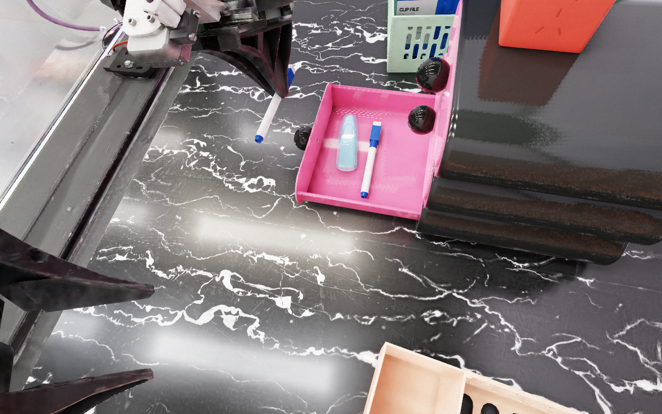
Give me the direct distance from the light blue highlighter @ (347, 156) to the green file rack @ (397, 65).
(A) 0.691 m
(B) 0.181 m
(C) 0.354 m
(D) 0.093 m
B
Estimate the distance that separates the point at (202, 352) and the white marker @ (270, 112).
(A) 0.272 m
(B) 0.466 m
A
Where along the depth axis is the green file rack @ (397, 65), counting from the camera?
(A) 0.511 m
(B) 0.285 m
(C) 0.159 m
A
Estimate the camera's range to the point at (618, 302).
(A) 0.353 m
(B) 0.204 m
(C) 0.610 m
A
